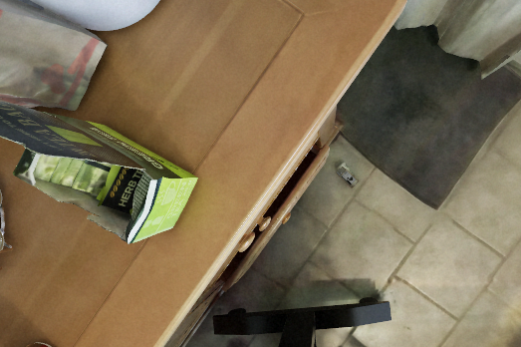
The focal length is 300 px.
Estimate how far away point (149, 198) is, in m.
0.27
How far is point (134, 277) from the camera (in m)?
0.37
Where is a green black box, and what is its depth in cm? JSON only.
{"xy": [88, 153], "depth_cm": 22.8}
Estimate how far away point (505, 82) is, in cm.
118.2
